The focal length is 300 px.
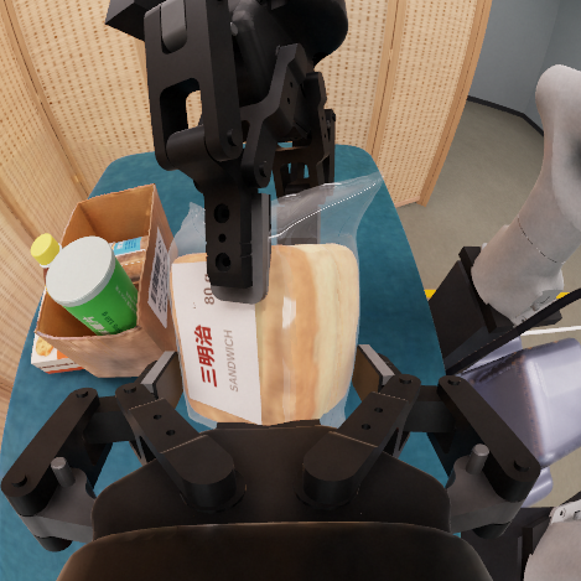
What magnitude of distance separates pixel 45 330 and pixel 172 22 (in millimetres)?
357

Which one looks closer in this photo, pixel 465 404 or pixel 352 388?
pixel 465 404

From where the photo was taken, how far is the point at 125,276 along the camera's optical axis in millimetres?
269

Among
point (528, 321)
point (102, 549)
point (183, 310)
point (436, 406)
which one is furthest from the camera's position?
point (528, 321)

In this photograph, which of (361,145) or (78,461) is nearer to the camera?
(78,461)

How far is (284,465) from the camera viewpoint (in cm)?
6.5

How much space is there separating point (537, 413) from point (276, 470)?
0.51 m

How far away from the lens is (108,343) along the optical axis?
27.3 cm

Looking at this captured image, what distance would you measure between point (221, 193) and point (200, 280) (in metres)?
0.04

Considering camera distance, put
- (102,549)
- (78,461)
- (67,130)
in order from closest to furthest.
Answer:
1. (102,549)
2. (78,461)
3. (67,130)

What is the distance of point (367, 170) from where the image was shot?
0.66 meters

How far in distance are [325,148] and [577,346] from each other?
2.033 ft

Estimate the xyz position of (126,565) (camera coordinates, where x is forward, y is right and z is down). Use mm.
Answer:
(18, -16, 28)

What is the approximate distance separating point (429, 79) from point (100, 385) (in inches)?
59.05

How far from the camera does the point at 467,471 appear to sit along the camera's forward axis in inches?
2.46

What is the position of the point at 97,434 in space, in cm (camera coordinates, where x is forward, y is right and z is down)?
(8.6, -7.0, 5.3)

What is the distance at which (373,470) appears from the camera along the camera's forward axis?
6.2 cm

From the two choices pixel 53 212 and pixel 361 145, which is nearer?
pixel 53 212

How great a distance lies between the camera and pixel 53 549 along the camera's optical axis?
41 millimetres

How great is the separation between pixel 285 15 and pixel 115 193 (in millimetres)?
395

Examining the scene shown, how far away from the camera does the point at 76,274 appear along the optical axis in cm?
22.3

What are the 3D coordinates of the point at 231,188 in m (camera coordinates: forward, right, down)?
(0.089, -0.018, -0.032)

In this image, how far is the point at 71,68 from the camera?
0.71 metres
